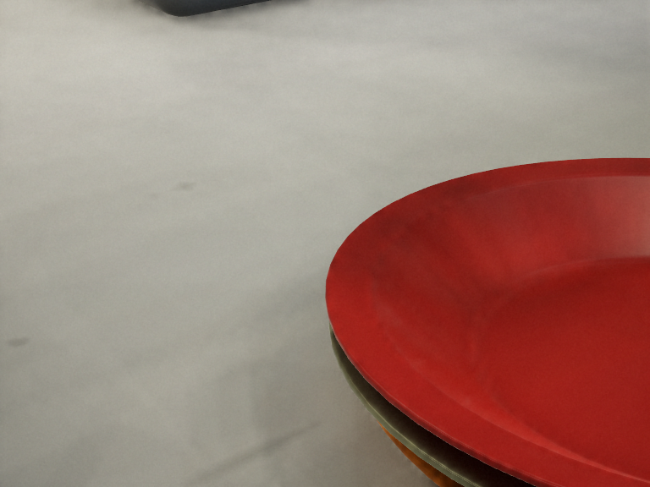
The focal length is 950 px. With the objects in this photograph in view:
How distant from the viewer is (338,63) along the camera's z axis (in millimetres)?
490

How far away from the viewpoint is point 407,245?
0.250 m

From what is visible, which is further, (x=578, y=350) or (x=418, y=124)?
(x=418, y=124)

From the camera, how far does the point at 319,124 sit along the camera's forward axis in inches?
16.47

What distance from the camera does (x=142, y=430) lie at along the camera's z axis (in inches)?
9.48

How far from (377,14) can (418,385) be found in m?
0.420

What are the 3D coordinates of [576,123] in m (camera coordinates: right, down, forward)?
(0.111, -0.053, 0.417)

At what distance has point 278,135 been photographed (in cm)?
40.8

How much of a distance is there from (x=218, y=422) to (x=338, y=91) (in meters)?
0.244

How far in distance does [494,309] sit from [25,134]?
0.246 m

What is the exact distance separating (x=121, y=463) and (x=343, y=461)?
0.054 m

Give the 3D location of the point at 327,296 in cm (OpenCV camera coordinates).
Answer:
(0.0, 1.2, 21.5)

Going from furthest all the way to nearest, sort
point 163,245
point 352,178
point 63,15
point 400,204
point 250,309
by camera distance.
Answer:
point 63,15 → point 352,178 → point 163,245 → point 250,309 → point 400,204

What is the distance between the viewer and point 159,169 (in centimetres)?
37.9

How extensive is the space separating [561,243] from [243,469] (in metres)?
0.113

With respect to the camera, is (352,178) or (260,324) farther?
(352,178)

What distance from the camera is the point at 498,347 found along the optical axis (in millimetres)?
231

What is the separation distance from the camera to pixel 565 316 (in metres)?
0.245

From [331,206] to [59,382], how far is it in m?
0.128

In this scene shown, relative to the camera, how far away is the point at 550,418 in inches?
8.01

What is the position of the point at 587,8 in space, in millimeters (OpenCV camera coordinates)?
(160, -143, 577)

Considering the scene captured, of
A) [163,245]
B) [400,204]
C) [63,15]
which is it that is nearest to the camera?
[400,204]

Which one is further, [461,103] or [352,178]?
[461,103]
